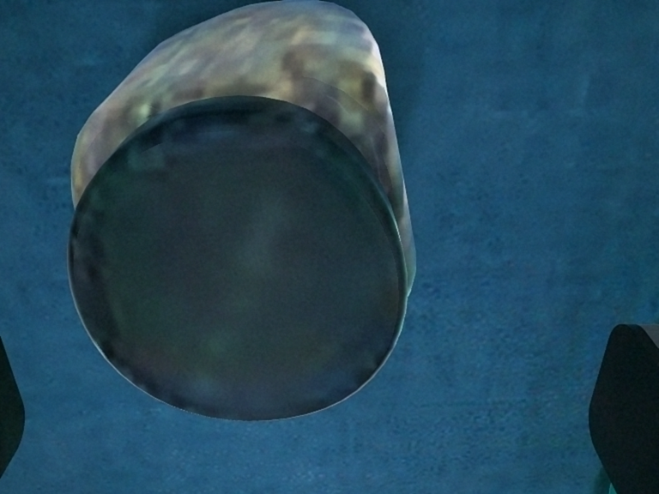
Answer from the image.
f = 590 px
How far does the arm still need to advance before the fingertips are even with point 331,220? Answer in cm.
Estimated 2 centimeters.
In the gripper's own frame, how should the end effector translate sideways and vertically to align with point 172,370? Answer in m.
Move 0.03 meters to the left and 0.02 meters down.
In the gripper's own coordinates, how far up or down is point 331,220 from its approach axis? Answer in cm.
The up/down offset of point 331,220 from the tool axis, in the gripper's own frame, is 1 centimeter up.
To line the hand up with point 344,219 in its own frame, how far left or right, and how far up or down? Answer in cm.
To line the gripper up with point 344,219 in its own frame, it should move 1 centimeter to the right and 1 centimeter up.
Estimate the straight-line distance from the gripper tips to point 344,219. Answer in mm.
I estimate 26 millimeters.
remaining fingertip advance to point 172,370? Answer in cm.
Point 172,370: 2 centimeters.
